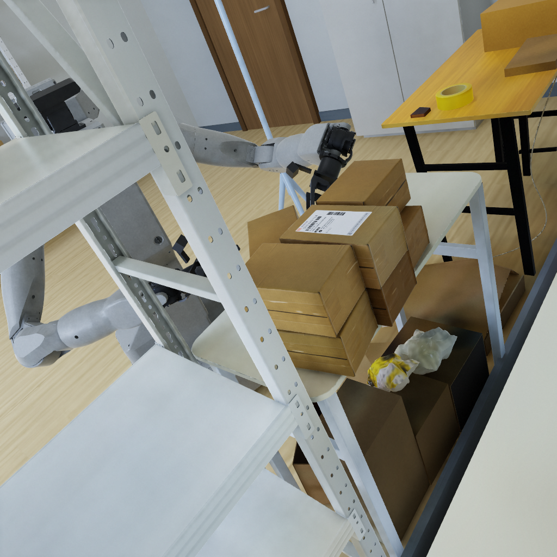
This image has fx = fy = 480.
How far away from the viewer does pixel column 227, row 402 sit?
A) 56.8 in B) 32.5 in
B
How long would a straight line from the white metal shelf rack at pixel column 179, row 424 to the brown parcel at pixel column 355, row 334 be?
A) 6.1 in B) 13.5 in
B
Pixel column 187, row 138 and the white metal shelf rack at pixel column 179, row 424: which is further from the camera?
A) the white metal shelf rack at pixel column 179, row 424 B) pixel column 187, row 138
B
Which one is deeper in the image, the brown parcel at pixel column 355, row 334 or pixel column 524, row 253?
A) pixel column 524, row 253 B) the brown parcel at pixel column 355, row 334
A
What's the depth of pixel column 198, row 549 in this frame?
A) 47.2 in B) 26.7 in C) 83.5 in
B
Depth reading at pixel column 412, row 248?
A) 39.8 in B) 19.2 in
A
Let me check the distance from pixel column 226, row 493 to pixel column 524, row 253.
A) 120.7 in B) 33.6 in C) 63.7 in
C
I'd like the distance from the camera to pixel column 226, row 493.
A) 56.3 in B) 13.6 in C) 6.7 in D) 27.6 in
D
